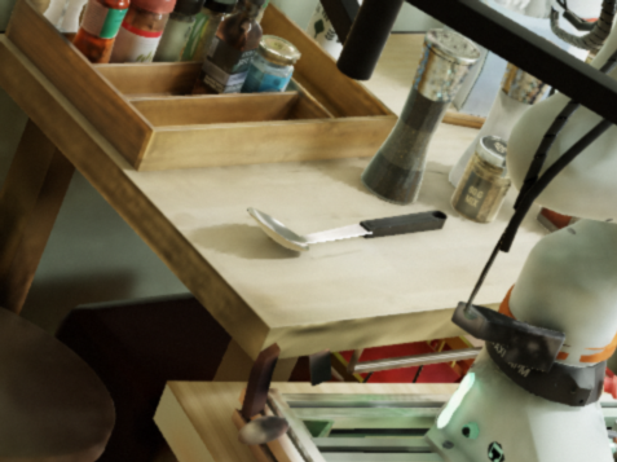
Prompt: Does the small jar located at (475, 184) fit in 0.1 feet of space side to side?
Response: no

